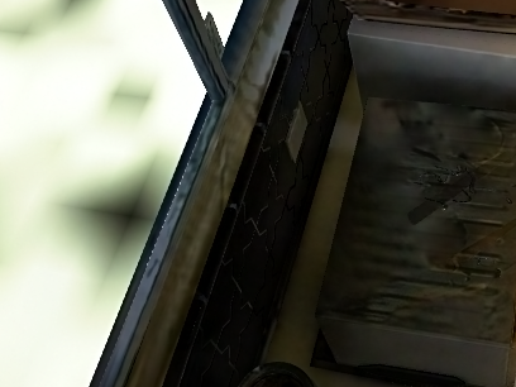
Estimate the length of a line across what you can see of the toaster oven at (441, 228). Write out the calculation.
Actual span ≈ 47.9 cm
Endpoints: (427, 384), (453, 105)
Apparent span = √((453 − 427)² + (384 − 105)²) = 280 px
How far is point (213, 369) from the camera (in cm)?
123.1
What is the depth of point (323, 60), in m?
1.60
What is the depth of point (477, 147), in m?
1.32
